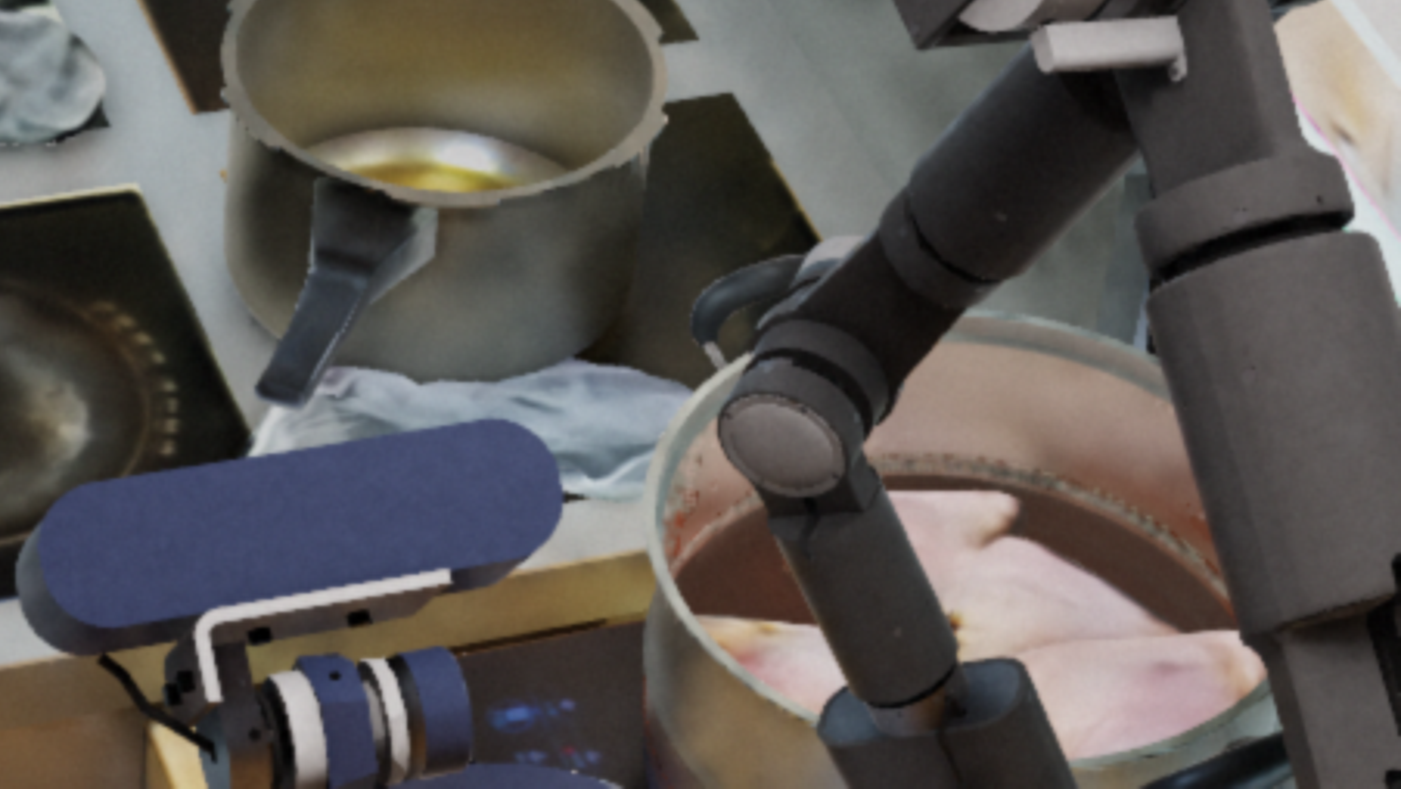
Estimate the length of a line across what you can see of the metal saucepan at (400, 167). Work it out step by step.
Physical size: about 21.8 cm
Endpoints: (227, 171), (649, 163)
Size in the image = sqrt((649 - 227)^2 + (171 - 163)^2) = 422 px
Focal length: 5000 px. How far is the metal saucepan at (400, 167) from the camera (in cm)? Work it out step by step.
Distance = focal length * physical size / size in the image = 5000 * 21.8 / 422 = 258.3 cm
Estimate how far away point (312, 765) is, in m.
1.421
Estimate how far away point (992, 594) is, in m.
2.408
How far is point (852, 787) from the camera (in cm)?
203.8
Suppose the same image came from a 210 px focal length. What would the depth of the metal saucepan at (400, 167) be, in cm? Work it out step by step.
Distance = focal length * physical size / size in the image = 210 * 21.8 / 422 = 10.8 cm
